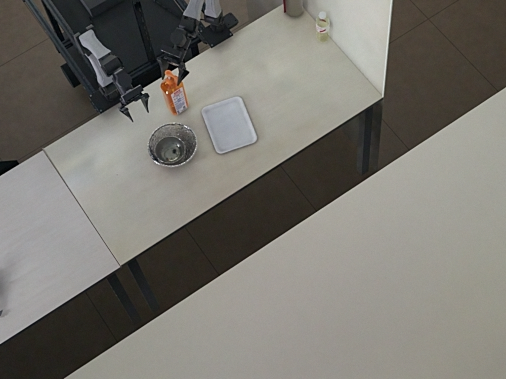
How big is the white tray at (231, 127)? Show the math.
Real span ≈ 19.2 cm
Edge pixels: (209, 132), (249, 117)
Span in pixels = √((249 - 209)² + (132 - 117)²) = 43 px
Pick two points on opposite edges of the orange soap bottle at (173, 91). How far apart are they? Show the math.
Real span ≈ 10.1 cm
Edge pixels: (163, 95), (184, 88)
Span in pixels = √((184 - 163)² + (95 - 88)²) = 22 px
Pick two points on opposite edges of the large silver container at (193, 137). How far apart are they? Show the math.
Real span ≈ 21.8 cm
Edge pixels: (147, 145), (197, 145)
Span in pixels = 197 - 147 = 50 px
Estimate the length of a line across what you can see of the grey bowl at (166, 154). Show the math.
Real span ≈ 13.4 cm
Edge pixels: (154, 151), (185, 151)
Span in pixels = 185 - 154 = 31 px
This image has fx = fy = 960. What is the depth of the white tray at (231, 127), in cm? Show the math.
Depth = focal length · real span / span in pixels = 960 · 19.2 / 43 = 428.7 cm
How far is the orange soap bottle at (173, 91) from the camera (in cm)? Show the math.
Depth = focal length · real span / span in pixels = 960 · 10.1 / 22 = 440.7 cm
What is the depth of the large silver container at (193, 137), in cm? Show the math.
Depth = focal length · real span / span in pixels = 960 · 21.8 / 50 = 418.6 cm
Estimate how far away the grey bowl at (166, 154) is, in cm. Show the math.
Depth = focal length · real span / span in pixels = 960 · 13.4 / 31 = 415.0 cm
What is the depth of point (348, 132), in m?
5.067
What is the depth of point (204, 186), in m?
4.205
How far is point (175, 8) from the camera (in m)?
4.618
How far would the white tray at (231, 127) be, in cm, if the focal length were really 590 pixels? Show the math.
Depth = focal length · real span / span in pixels = 590 · 19.2 / 43 = 263.4 cm
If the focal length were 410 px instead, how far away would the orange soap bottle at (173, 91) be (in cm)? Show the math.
Depth = focal length · real span / span in pixels = 410 · 10.1 / 22 = 188.2 cm
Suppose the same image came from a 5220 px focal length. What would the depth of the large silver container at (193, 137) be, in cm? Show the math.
Depth = focal length · real span / span in pixels = 5220 · 21.8 / 50 = 2275.9 cm
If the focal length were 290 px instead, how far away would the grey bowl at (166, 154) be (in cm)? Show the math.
Depth = focal length · real span / span in pixels = 290 · 13.4 / 31 = 125.4 cm
